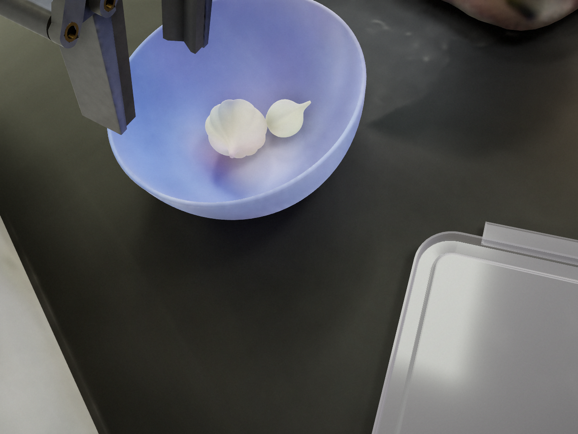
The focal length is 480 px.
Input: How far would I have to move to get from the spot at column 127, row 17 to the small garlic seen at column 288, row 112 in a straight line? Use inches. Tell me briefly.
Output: I'd say 8.3 in.
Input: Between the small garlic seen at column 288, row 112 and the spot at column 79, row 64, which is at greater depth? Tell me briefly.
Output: The more distant is the small garlic seen at column 288, row 112.
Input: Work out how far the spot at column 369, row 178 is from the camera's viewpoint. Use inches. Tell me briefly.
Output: Depth: 12.2 in.
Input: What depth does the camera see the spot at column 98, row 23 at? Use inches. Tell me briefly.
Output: Approximately 6.4 in.
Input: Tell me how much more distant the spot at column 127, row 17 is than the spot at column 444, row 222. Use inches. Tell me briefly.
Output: Roughly 5.4 in farther from the camera.
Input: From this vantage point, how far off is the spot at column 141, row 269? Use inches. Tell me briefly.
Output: Around 12.4 in.
